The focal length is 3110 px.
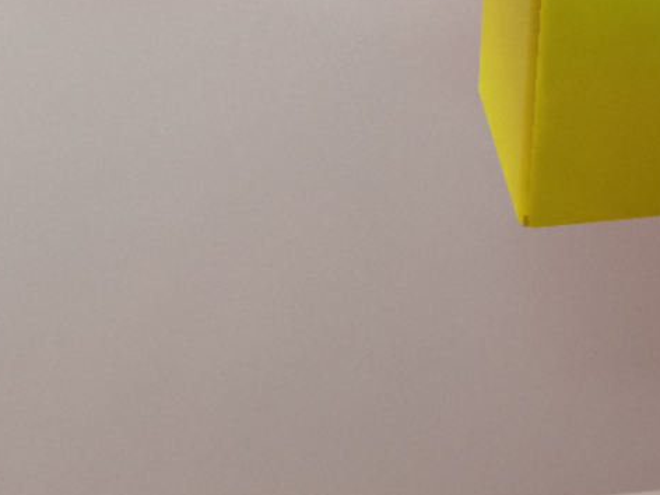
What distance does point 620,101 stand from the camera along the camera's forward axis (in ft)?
3.27

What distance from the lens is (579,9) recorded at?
970 mm

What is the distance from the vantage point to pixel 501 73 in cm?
103.4

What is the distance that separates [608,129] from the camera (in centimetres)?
100.4

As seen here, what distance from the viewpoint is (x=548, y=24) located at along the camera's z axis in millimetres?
972

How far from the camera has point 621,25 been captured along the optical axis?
0.98 metres

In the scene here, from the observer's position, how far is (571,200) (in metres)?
1.02
